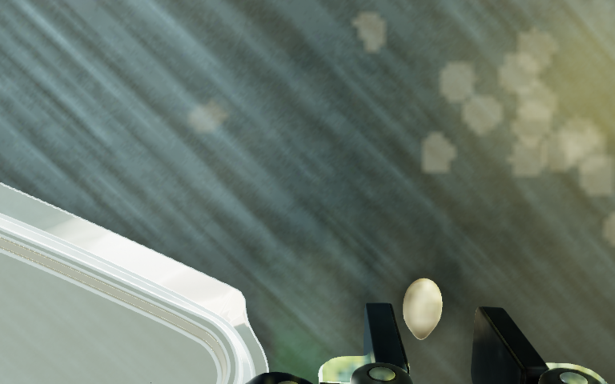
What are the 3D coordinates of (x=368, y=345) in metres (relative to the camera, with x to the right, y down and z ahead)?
(0.015, 0.037, 0.149)

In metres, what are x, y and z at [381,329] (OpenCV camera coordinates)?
(0.017, 0.032, 0.146)

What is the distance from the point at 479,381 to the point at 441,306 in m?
0.027

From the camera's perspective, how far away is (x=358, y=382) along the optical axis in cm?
11.7

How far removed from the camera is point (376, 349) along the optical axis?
136mm

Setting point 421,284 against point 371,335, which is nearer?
point 371,335

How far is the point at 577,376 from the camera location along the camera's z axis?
11.8 cm

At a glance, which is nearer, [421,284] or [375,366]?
[375,366]

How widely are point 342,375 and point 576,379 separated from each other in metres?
0.045

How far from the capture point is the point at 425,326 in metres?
0.181

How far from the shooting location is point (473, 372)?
0.164 metres

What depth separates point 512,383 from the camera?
0.438 feet

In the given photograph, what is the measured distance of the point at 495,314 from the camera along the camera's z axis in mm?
156

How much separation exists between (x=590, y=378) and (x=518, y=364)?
16 millimetres

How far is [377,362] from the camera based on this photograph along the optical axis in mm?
130
